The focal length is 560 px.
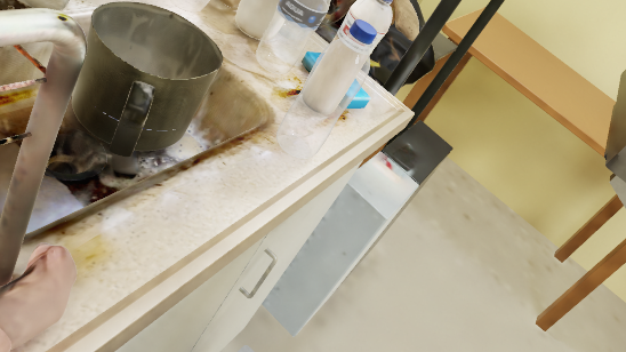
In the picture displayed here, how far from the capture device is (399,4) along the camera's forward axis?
118.1cm

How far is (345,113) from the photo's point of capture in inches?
37.90

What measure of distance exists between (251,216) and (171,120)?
8.47 inches

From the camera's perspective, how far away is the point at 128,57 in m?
0.892

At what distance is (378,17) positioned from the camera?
2.632 feet

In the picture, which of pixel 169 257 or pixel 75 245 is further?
pixel 169 257

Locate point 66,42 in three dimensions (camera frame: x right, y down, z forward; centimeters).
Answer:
(-13.8, -7.6, 33.1)

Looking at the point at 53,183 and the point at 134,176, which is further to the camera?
the point at 134,176

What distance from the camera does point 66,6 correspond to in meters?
0.812

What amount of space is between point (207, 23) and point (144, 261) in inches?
20.15

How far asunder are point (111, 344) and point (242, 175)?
0.272m

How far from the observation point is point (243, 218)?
2.222ft

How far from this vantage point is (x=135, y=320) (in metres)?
0.525

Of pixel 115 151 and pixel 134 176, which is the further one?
pixel 134 176

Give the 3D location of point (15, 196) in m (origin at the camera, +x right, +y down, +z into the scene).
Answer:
(-0.203, 0.012, 0.416)

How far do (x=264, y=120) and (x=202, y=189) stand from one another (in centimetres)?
19.4

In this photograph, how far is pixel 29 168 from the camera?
1.314 feet
